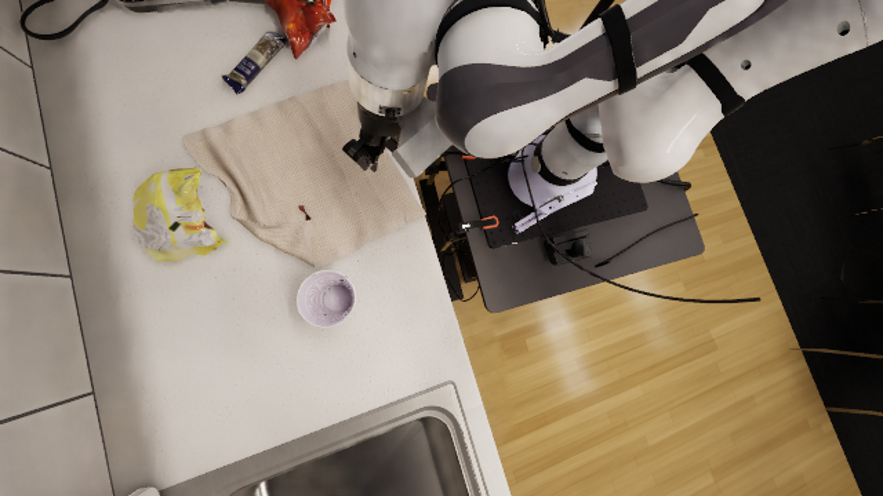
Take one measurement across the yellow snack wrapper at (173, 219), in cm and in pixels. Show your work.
Real size ≈ 15.1 cm
Edge pixels: (156, 172), (187, 256)
Size in the image = √((187 − 156)² + (256 − 172)²) = 90 px
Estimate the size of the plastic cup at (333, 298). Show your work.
Real size ≈ 9.5 cm
Edge pixels: (296, 298), (355, 298)
Size in the image = 355 − 296 = 59 px
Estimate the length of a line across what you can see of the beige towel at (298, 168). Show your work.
Real size ≈ 35.1 cm
Edge pixels: (262, 107), (348, 254)
Size in the image = √((348 − 262)² + (254 − 107)²) = 170 px
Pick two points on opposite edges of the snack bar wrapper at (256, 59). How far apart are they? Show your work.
Real size ≈ 15.8 cm
Edge pixels: (229, 86), (282, 35)
Size in the image = √((282 − 229)² + (86 − 35)²) = 74 px
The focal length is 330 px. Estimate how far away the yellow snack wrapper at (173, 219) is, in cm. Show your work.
Depth = focal length × real size / size in the image = 330 × 15.1 / 90 = 55.4 cm
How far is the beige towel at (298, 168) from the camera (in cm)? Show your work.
Depth = focal length × real size / size in the image = 330 × 35.1 / 170 = 68.1 cm
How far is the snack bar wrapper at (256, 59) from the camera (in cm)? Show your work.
Depth = focal length × real size / size in the image = 330 × 15.8 / 74 = 70.5 cm
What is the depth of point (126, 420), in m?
0.55
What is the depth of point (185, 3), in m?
0.68
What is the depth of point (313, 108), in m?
0.69
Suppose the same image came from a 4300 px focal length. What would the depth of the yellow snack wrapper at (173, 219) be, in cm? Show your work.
Depth = focal length × real size / size in the image = 4300 × 15.1 / 90 = 721.4 cm
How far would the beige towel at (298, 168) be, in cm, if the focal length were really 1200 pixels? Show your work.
Depth = focal length × real size / size in the image = 1200 × 35.1 / 170 = 247.8 cm
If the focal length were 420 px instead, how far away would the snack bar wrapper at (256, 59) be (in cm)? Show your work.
Depth = focal length × real size / size in the image = 420 × 15.8 / 74 = 89.7 cm
